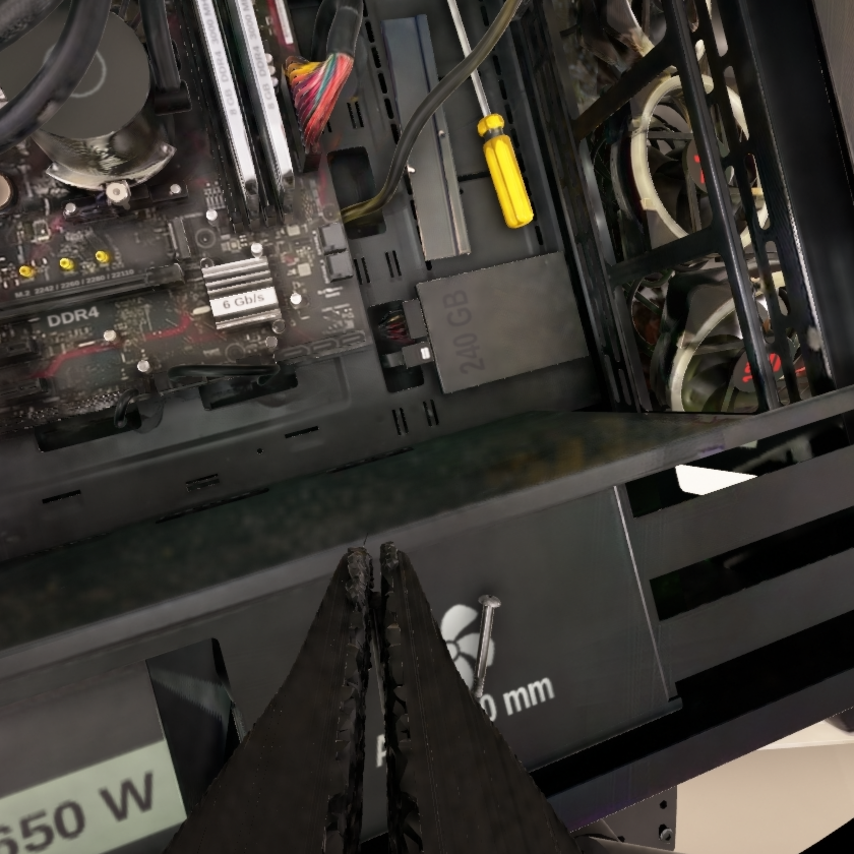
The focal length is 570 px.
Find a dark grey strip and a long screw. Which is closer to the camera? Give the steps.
Dark grey strip: pixel (440, 196), depth ≈ 35.2 cm
Long screw: pixel (487, 599), depth ≈ 16.7 cm
Depths: 16.7 < 35.2
Answer: long screw
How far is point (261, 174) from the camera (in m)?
0.322
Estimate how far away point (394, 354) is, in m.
0.342
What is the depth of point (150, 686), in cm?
16.7
